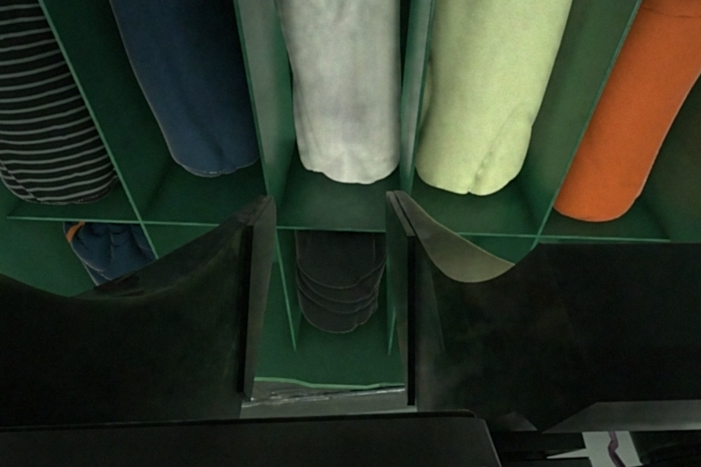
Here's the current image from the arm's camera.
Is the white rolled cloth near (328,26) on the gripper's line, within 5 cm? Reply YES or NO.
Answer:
YES
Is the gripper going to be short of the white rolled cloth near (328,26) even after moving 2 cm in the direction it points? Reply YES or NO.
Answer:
YES
